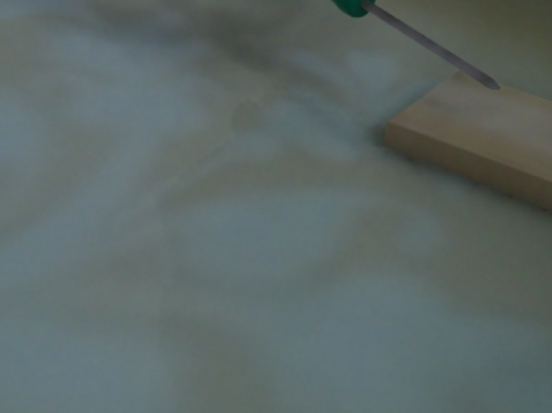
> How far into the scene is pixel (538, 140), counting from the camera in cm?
Pixel (538, 140) is at a depth of 46.4 centimetres.
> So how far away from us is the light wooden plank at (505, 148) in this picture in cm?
The range from the camera to the light wooden plank at (505, 148) is 45.3 centimetres.
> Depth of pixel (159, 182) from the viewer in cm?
The depth of pixel (159, 182) is 42.3 centimetres.
